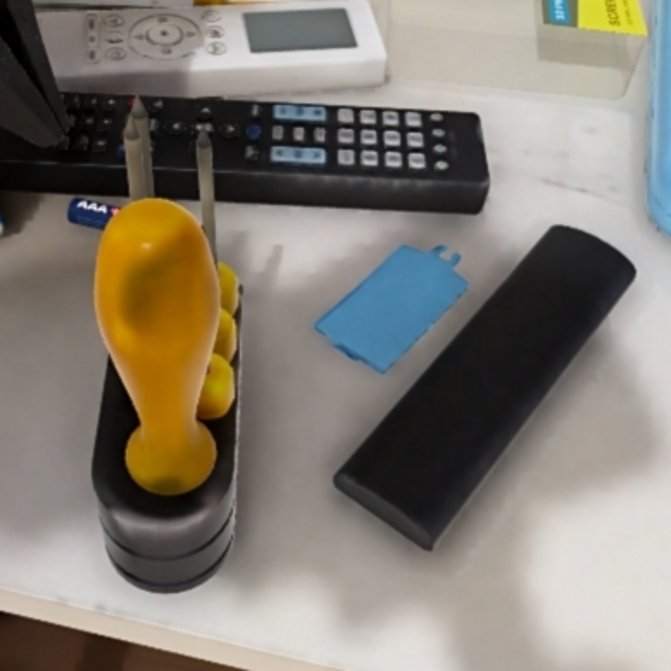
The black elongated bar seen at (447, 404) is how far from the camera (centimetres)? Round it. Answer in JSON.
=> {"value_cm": 34}
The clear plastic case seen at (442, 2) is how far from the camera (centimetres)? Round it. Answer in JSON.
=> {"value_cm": 45}
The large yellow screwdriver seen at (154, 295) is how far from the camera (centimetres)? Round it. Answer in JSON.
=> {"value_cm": 21}
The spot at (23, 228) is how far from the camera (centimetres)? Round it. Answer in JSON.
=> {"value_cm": 40}
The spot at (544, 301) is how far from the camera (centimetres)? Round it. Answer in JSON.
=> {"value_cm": 37}
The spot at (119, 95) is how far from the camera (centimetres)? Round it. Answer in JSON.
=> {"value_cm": 42}
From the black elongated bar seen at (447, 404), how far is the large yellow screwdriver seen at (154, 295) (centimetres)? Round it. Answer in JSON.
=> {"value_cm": 16}
